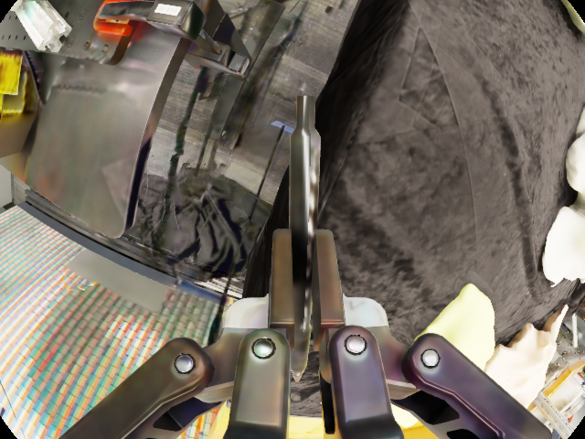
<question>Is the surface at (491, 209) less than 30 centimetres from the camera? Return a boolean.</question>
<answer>True</answer>
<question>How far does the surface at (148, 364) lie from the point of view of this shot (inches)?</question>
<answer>Approx. 1.7 inches</answer>
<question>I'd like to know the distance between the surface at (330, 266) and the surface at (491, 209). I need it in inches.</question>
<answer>Approx. 6.0 inches</answer>
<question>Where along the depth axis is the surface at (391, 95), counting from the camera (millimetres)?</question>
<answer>Approx. 111 millimetres</answer>
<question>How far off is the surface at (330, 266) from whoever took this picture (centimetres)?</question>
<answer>Approx. 7.1 centimetres</answer>
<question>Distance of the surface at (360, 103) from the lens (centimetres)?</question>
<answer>Approx. 12.6 centimetres</answer>
